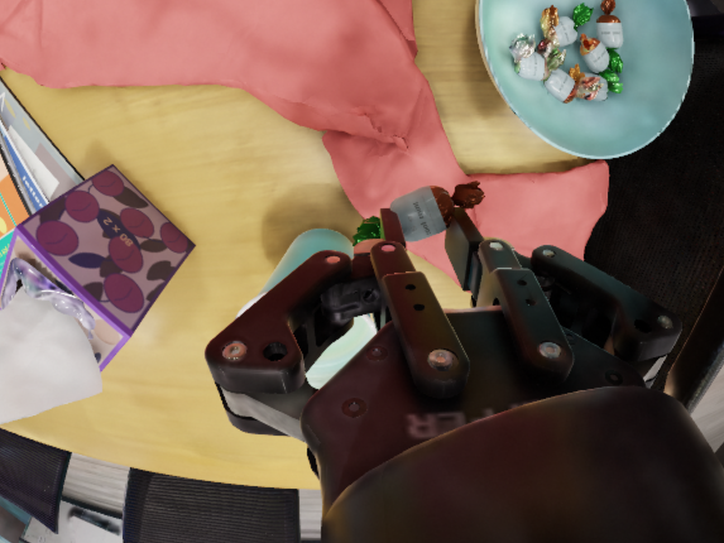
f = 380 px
**Need depth of the grey magazine seen at (x=36, y=144) from the camera. (Unit: cm)**
26 cm.

**Need depth of the spot at pixel (x=171, y=450) from the camera. (Unit: cm)**
54 cm.

**Need depth of the purple tissue box seen at (x=77, y=265) from the camera. (Unit: cm)**
21 cm.

**Need depth of the mint seen at (x=418, y=211) from the camera. (Unit: cm)**
16 cm.

